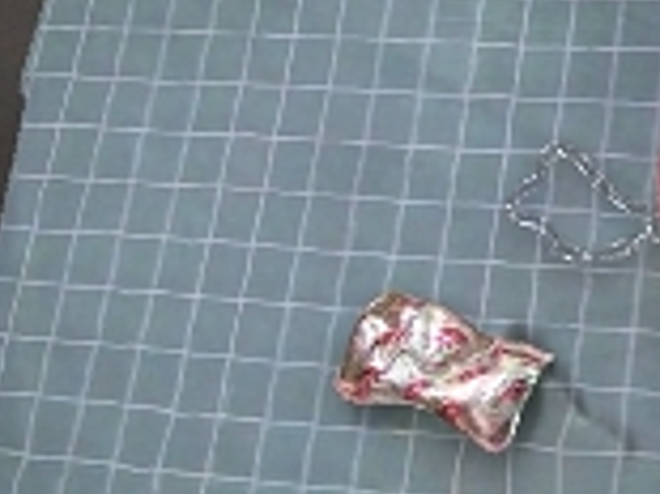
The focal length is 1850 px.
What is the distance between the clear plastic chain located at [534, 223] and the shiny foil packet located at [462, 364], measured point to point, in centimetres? It comes to 13 centimetres.
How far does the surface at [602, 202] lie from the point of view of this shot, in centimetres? 143 centimetres.
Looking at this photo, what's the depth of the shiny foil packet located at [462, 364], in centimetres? It's about 138 centimetres away.
